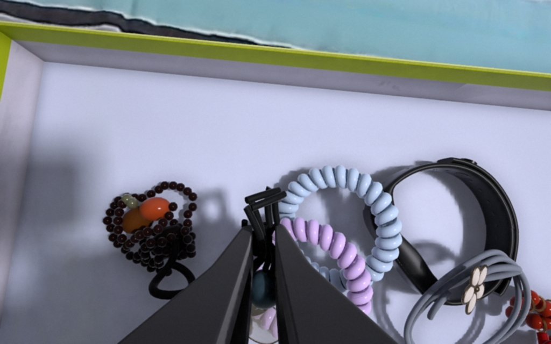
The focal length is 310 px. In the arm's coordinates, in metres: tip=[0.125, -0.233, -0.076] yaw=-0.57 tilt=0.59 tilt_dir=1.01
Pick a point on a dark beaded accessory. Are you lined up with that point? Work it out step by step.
Dark beaded accessory: pixel (179, 243)
Spot straight below the gripper: (264, 234)
Error right in the image ≈ -0.036 m
Error up in the image ≈ -0.004 m
Image right, in the arm's axes = (cos(yaw), sin(yaw)) = (cos(-0.57), sin(-0.57)) = (0.842, -0.540)
Image up, in the arm's axes = (-sin(yaw), cos(yaw)) = (0.540, 0.842)
Move = error right × image right + error up × image up = -0.036 × (0.842, -0.540) + (-0.004) × (0.540, 0.842) = (-0.032, 0.016) m
Target = tip + move = (0.125, -0.233) + (-0.032, 0.016) = (0.093, -0.217) m
Distance to move = √((-0.032)² + 0.016²) = 0.036 m
Lined up (within 0.02 m)? 0.036 ≥ 0.02, so no
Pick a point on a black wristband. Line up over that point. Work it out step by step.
Black wristband: pixel (465, 169)
Spot straight below the gripper: (264, 234)
Error right in the image ≈ 0.083 m
Error up in the image ≈ 0.026 m
Image right, in the arm's axes = (cos(yaw), sin(yaw)) = (cos(-0.57), sin(-0.57)) = (0.842, -0.540)
Image up, in the arm's axes = (-sin(yaw), cos(yaw)) = (0.540, 0.842)
Move = error right × image right + error up × image up = 0.083 × (0.842, -0.540) + 0.026 × (0.540, 0.842) = (0.084, -0.023) m
Target = tip + move = (0.125, -0.233) + (0.084, -0.023) = (0.209, -0.256) m
Distance to move = √(0.084² + (-0.023)²) = 0.087 m
Lined up to begin with (within 0.02 m)? 0.087 ≥ 0.02, so no
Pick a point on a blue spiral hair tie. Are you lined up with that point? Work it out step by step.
Blue spiral hair tie: pixel (339, 178)
Spot straight below the gripper: (264, 234)
Error right in the image ≈ 0.030 m
Error up in the image ≈ 0.022 m
Image right, in the arm's axes = (cos(yaw), sin(yaw)) = (cos(-0.57), sin(-0.57)) = (0.842, -0.540)
Image up, in the arm's axes = (-sin(yaw), cos(yaw)) = (0.540, 0.842)
Move = error right × image right + error up × image up = 0.030 × (0.842, -0.540) + 0.022 × (0.540, 0.842) = (0.037, 0.002) m
Target = tip + move = (0.125, -0.233) + (0.037, 0.002) = (0.162, -0.231) m
Distance to move = √(0.037² + 0.002²) = 0.037 m
Lined up (within 0.02 m)? 0.037 ≥ 0.02, so no
